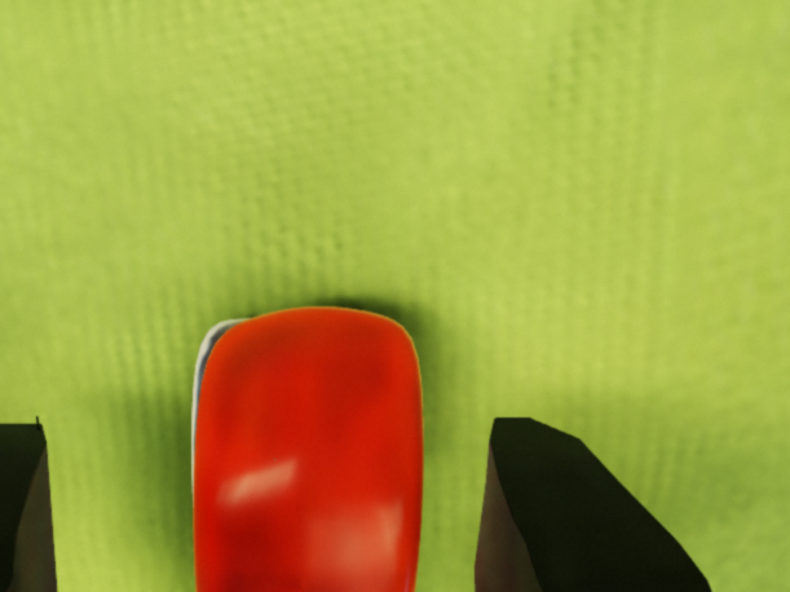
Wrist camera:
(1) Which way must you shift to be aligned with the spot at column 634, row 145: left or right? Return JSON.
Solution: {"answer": "right"}
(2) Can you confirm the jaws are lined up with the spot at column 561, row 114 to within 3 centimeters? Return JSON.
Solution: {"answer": false}
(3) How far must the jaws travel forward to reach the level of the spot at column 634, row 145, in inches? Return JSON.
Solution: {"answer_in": 0.7}
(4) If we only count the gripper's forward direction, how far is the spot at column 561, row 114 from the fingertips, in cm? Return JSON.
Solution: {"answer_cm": 1.9}
